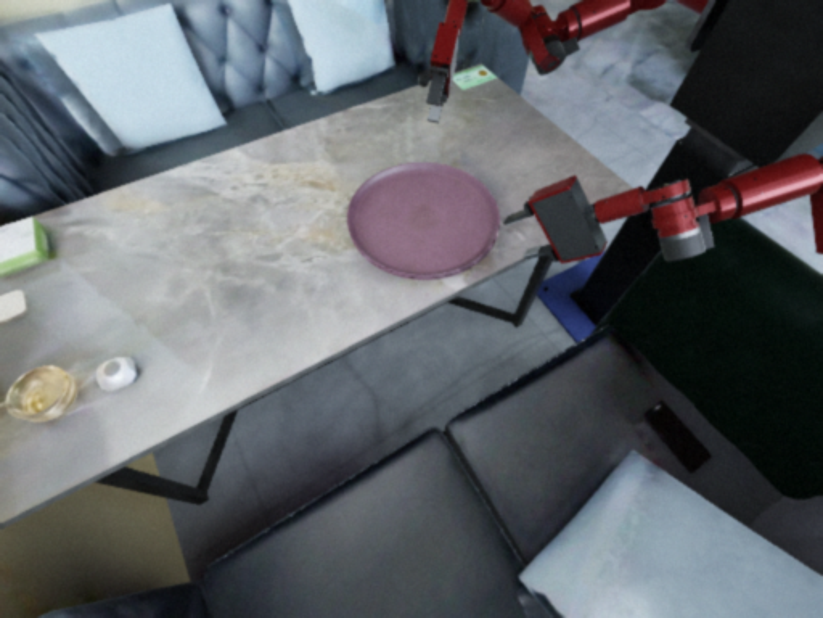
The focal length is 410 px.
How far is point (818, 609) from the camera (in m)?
0.627
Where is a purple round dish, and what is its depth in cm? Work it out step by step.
Location: (405, 211)
Edge pixels: (347, 219), (499, 219)
Size in the image = 499 - 347 = 152 px
Physical size ≈ 35.2 cm
Distance = focal length · physical size / size in the image = 410 · 35.2 / 152 = 94.9 cm
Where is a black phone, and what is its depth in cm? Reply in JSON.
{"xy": [687, 453], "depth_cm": 97.2}
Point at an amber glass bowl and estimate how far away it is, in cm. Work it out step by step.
Location: (34, 395)
Edge pixels: (22, 375), (61, 415)
Size in the image = √((61 - 22)² + (415 - 375)²) = 56 px
Physical size ≈ 10.3 cm
Distance = focal length · physical size / size in the image = 410 · 10.3 / 56 = 75.4 cm
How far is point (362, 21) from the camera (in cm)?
160.7
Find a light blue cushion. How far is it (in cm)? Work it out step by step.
Location: (161, 86)
Edge pixels: (86, 99), (191, 51)
Size in the image = √((191 - 86)² + (99 - 51)²) = 115 px
Physical size ≈ 37.9 cm
Distance = focal length · physical size / size in the image = 410 · 37.9 / 115 = 135.1 cm
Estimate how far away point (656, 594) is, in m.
0.692
